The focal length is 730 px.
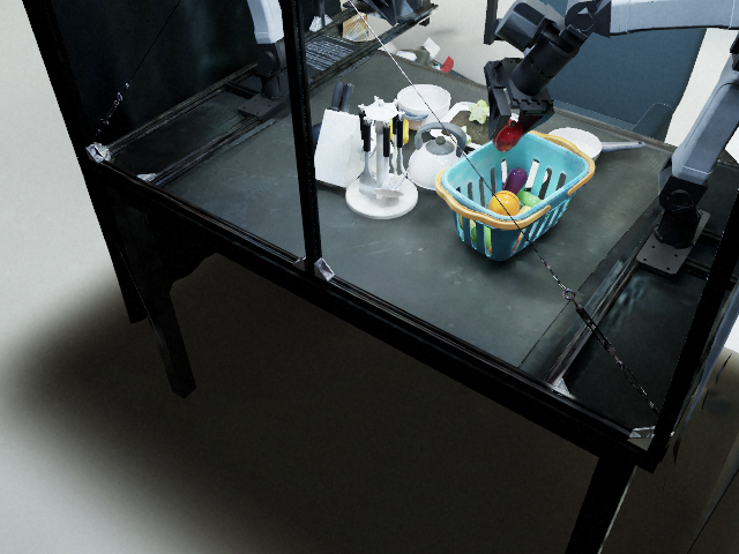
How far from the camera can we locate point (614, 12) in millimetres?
1034

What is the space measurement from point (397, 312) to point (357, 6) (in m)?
1.158

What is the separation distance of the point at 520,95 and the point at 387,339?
0.462 meters

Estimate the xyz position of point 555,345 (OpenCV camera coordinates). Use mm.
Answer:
(291, 107, 1143)

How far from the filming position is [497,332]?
3.814 ft

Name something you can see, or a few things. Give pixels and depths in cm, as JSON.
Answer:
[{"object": "toy basket", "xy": [577, 161], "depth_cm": 128.9}, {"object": "toy skimmer", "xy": [387, 191], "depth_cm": 134.2}]

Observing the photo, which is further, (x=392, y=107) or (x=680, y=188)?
(x=392, y=107)

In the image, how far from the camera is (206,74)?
181.8 cm

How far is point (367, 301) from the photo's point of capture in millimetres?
1192

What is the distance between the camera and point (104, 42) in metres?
1.452

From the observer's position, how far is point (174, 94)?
1712mm

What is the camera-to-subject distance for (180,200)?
1399mm

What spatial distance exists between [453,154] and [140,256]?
0.751 m

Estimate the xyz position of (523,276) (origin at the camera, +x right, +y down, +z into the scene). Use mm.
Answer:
(265, -1, 1256)

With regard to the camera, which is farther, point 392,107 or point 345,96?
point 345,96

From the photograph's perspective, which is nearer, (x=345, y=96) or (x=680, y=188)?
(x=680, y=188)

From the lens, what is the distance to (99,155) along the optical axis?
1.499m

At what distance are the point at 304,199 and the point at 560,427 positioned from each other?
52.8 centimetres
